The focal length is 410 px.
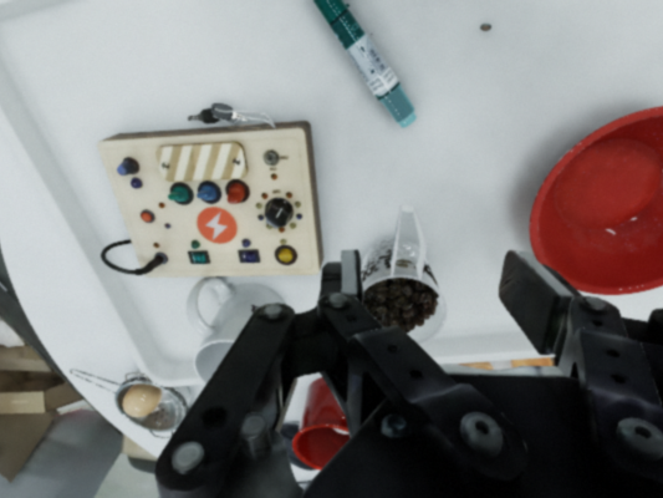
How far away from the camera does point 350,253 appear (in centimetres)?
15.5

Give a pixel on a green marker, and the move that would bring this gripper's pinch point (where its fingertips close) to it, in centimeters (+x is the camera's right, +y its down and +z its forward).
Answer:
(367, 56), offset (-1.0, -15.9, 15.7)

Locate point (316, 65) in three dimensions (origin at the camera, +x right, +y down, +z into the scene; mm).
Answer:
(-13, -157, 351)

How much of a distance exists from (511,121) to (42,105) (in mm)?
437

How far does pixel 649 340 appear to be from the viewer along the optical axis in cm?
11.2

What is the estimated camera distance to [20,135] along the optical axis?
382 mm

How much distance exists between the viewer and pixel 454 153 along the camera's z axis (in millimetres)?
380

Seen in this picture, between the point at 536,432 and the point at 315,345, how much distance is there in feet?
0.186

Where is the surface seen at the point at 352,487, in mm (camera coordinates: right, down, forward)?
(4, 40, 69)

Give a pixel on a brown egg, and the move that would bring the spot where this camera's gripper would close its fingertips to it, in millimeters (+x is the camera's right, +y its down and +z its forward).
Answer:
(137,405), offset (-294, 198, 364)

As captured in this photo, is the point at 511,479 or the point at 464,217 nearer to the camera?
the point at 511,479

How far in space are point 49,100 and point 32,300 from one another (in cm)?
27.8

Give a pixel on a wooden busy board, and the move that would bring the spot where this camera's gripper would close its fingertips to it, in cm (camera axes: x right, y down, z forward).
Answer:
[266, 198], offset (-9.9, -5.4, 21.5)

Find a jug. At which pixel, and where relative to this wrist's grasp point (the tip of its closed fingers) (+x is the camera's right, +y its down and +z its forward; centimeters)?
(401,245), offset (2.2, -1.0, 19.1)

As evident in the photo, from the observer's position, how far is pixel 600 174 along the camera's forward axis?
0.375 metres

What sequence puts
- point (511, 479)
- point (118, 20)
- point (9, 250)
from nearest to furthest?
point (511, 479) → point (118, 20) → point (9, 250)

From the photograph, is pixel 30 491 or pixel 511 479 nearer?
pixel 511 479

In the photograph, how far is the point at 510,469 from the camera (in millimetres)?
64

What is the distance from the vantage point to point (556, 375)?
9.4cm

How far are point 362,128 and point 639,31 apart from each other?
8.76 inches

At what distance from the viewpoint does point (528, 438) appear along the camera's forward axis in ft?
0.256
